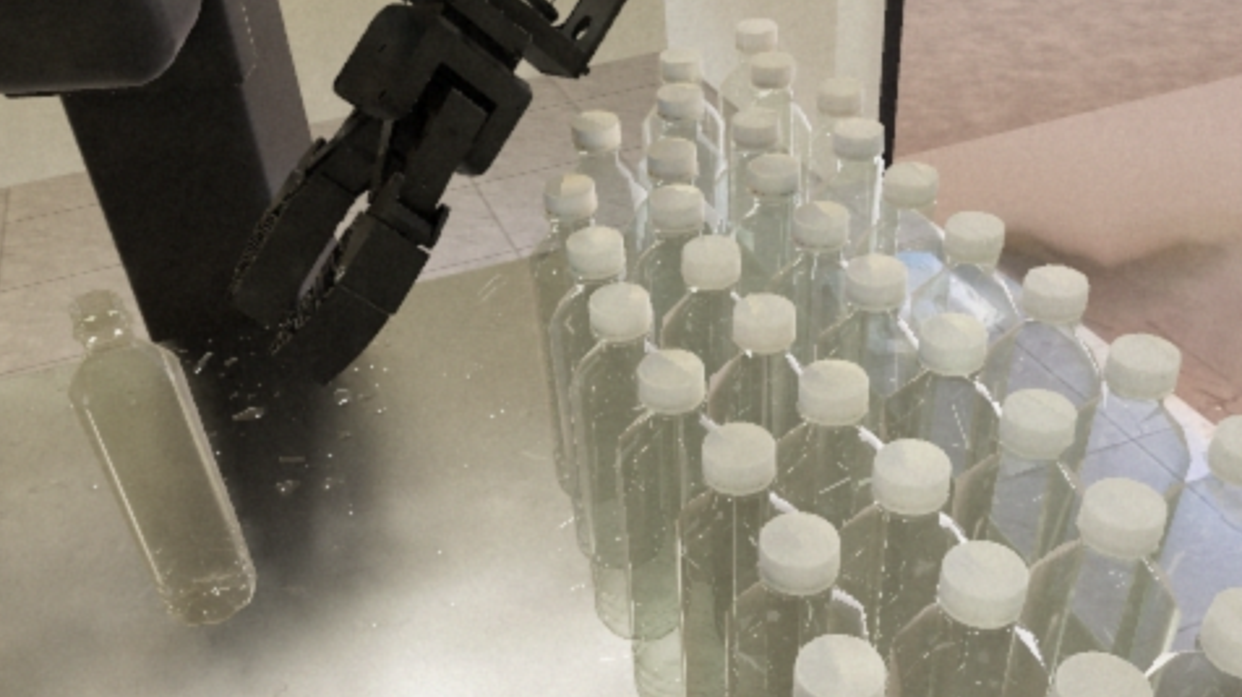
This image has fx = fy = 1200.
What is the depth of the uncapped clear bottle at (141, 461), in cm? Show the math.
Physical size ≈ 5.8 cm
Opposite edges: (104, 479), (205, 433)
Size in the image = √((205 - 104)² + (479 - 433)²) = 111 px
Distance from the camera = focal length · physical size / size in the image = 1200 · 5.8 / 111 = 62.7 cm
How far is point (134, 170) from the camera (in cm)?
98.1
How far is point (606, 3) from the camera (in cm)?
53.9
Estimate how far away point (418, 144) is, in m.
0.48
